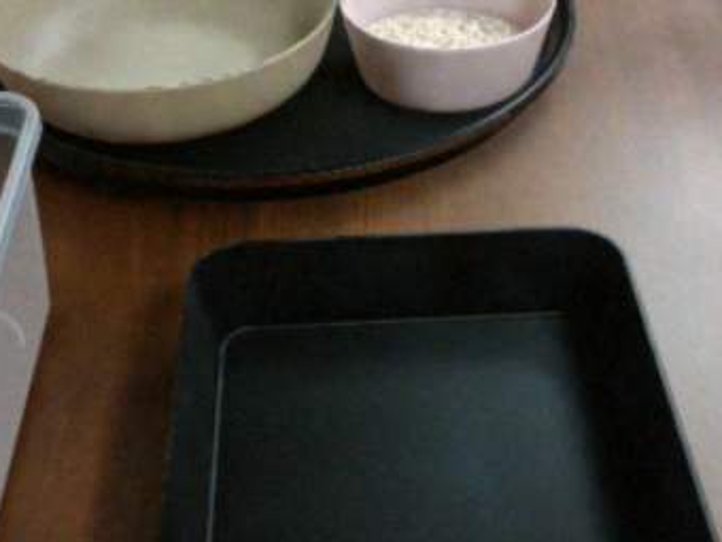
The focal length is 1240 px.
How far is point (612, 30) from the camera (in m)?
0.76
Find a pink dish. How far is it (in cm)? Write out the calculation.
Location: (400, 79)
Edge pixels: (355, 56), (537, 56)
Span in the image = 537 - 355 = 182 px
True span: about 9.9 cm
Depth = focal length * true span / span in the image = 1240 * 9.9 / 182 = 67.5 cm
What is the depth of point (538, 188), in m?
0.64
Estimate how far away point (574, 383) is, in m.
0.53
